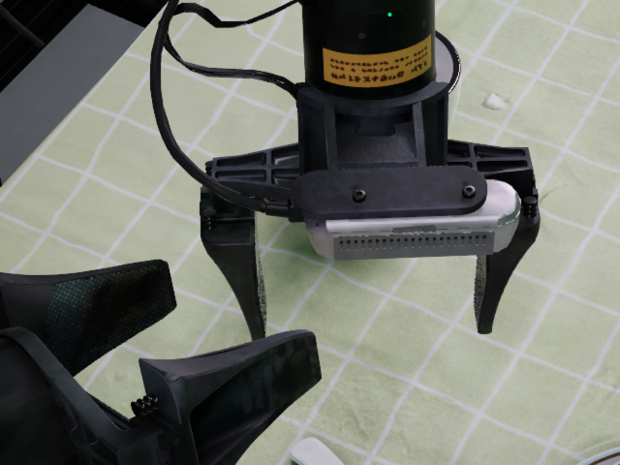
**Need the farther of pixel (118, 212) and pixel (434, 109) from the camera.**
Pixel (118, 212).

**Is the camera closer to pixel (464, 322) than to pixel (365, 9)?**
No.

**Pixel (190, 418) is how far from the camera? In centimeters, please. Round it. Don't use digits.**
Sixty-nine centimetres.

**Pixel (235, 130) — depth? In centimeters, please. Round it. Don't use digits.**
One hundred sixteen centimetres.

